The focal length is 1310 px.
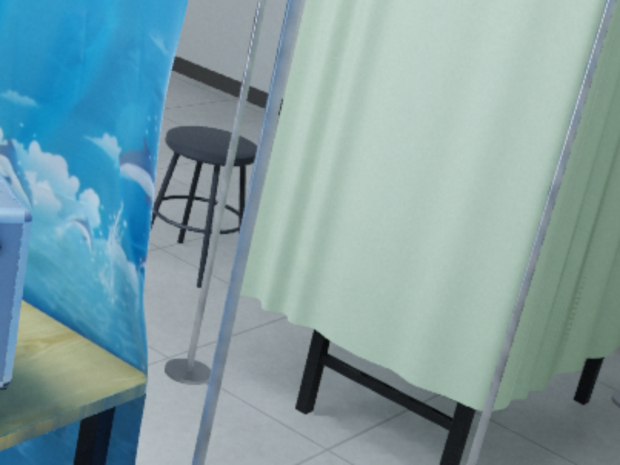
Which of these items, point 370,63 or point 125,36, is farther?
point 370,63

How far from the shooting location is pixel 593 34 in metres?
3.03

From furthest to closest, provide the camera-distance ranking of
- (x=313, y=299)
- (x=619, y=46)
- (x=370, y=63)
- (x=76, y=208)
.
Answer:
(x=313, y=299)
(x=370, y=63)
(x=619, y=46)
(x=76, y=208)

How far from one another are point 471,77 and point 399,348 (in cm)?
73.1

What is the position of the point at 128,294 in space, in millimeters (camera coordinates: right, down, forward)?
(-305, 105, 2186)

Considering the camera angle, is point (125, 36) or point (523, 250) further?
point (523, 250)

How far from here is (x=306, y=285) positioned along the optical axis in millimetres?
3551

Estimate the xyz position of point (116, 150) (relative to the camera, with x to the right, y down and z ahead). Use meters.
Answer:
(-0.322, -0.137, 2.168)

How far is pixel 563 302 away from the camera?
3.44 meters

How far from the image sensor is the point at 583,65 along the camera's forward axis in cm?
305.2

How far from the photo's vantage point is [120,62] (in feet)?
6.95

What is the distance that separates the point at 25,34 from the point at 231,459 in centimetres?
154.0

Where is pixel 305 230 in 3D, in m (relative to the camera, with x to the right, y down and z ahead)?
(-0.013, -0.006, 3.555)

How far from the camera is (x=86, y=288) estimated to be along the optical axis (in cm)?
226.1

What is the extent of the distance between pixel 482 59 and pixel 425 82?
158mm

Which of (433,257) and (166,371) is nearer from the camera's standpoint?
(433,257)

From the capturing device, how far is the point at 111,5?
2109 millimetres

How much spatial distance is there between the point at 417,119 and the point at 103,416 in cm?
140.5

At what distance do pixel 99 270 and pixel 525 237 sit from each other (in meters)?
1.29

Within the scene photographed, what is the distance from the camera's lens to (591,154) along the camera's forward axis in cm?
323.1

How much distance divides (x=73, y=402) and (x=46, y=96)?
543 millimetres

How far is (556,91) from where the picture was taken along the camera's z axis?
3086mm

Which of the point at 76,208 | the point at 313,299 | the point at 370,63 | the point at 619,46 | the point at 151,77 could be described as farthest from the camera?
the point at 313,299
